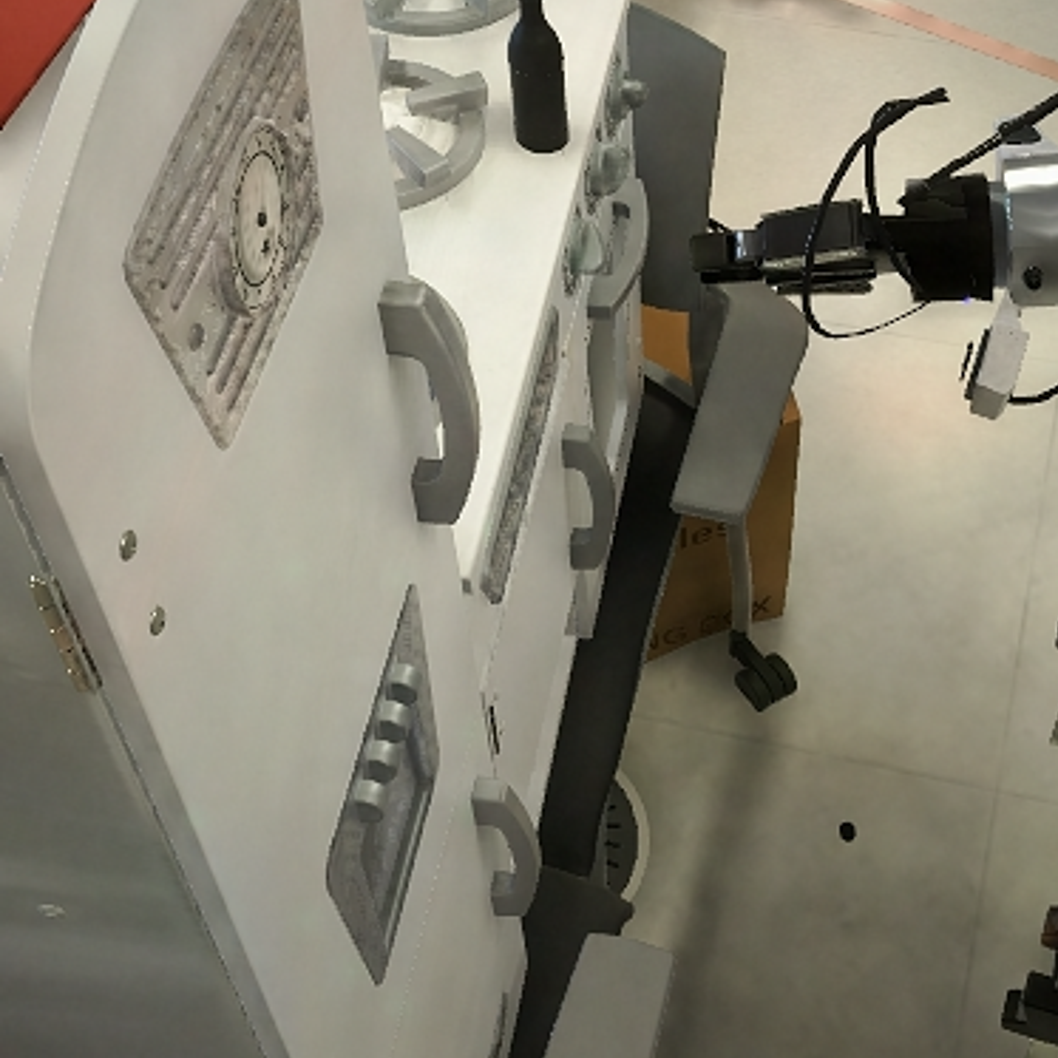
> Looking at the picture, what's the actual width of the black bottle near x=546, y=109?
3.0 centimetres
